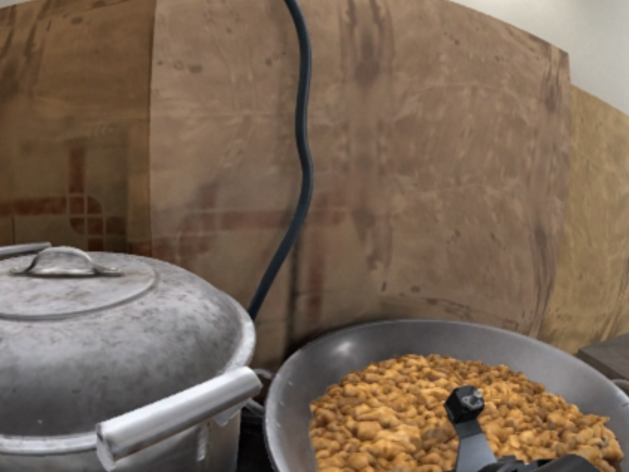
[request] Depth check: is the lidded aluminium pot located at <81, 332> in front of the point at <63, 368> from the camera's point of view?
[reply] no
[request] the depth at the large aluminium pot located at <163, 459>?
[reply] 0.223 m
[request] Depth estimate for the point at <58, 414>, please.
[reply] 0.170 m
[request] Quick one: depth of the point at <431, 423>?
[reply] 0.474 m
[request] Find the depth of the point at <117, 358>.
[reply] 0.219 m
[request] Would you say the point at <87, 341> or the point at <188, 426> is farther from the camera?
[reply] the point at <87, 341>
